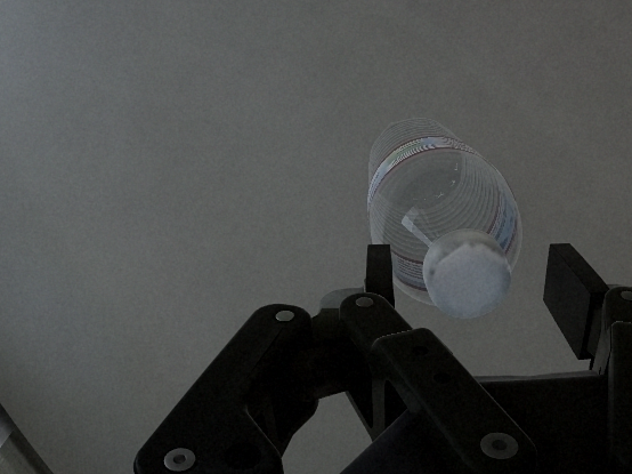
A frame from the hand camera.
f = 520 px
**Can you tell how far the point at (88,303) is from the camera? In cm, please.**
The range from the camera to the point at (88,303) is 40.1 cm.

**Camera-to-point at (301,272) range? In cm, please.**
From where the picture was taken, the point at (301,272) is about 37.6 cm away.

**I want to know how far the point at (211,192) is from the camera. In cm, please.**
The point at (211,192) is at a depth of 36.1 cm.

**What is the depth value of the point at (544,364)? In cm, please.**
The z-distance from the camera to the point at (544,364) is 38.6 cm.

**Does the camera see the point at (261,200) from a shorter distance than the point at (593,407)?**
Nope.

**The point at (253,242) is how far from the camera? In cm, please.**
The range from the camera to the point at (253,242) is 37.1 cm.

